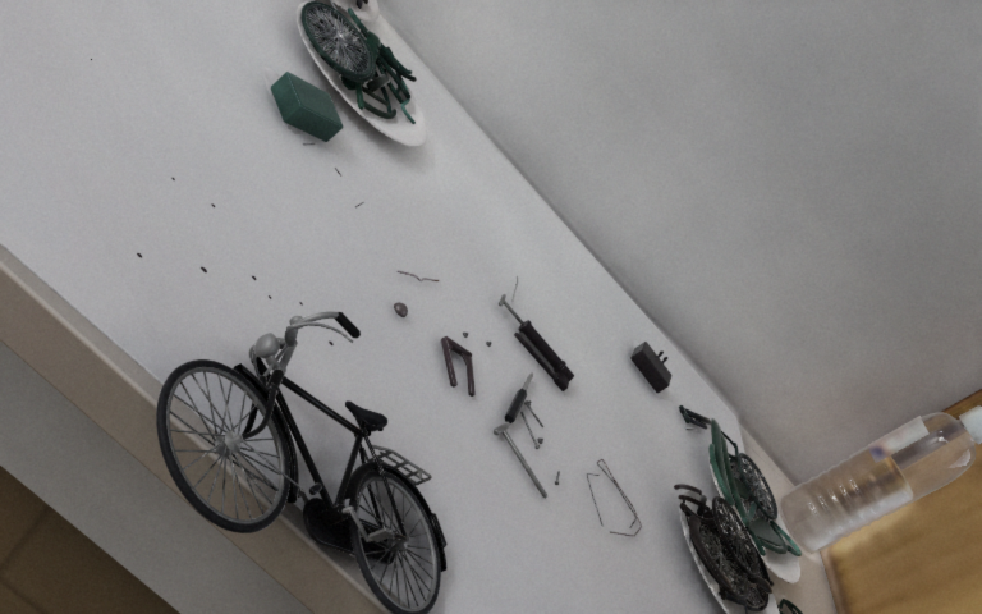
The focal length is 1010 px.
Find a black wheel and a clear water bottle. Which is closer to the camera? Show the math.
Black wheel: at (720, 499), depth: about 79.2 cm
Clear water bottle: at (912, 449), depth: about 94.4 cm
Depths: 79.2 < 94.4
Closer to the camera: black wheel
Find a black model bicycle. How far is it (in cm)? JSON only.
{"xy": [358, 534], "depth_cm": 42.7}
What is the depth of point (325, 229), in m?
0.597
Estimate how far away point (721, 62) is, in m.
0.924
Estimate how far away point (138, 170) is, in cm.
48.3
